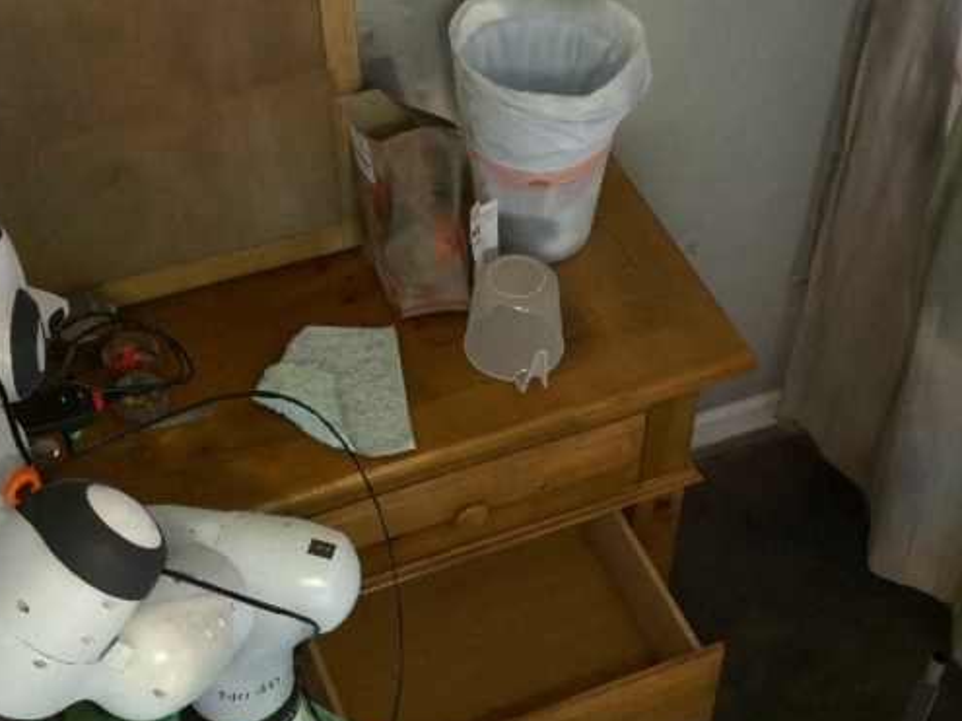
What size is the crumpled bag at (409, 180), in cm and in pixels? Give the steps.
Physical size ≈ 28.1 cm
Edges: (396, 101), (432, 312)
Size in pixels = sqrt((432 - 396)^2 + (312 - 101)^2) = 214 px
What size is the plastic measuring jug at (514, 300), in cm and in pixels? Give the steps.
Physical size ≈ 16.1 cm
Edges: (514, 255), (514, 380)
Size in pixels = 380 - 255 = 125 px
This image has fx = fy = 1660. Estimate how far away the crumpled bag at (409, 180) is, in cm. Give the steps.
Distance from the camera = focal length * physical size / size in pixels = 1660 * 28.1 / 214 = 218.0 cm
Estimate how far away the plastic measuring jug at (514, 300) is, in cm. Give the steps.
Distance from the camera = focal length * physical size / size in pixels = 1660 * 16.1 / 125 = 213.8 cm
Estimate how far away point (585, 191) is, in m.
2.205
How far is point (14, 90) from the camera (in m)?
1.924
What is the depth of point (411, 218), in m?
2.099
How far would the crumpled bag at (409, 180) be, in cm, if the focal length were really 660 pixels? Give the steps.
Distance from the camera = focal length * physical size / size in pixels = 660 * 28.1 / 214 = 86.7 cm
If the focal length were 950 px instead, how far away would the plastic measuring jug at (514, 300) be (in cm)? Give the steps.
Distance from the camera = focal length * physical size / size in pixels = 950 * 16.1 / 125 = 122.4 cm
